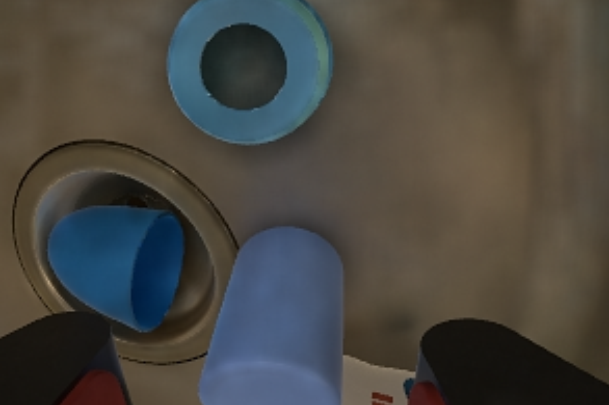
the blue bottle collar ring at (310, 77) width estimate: 0.045 metres
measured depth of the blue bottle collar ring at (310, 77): 0.096 metres
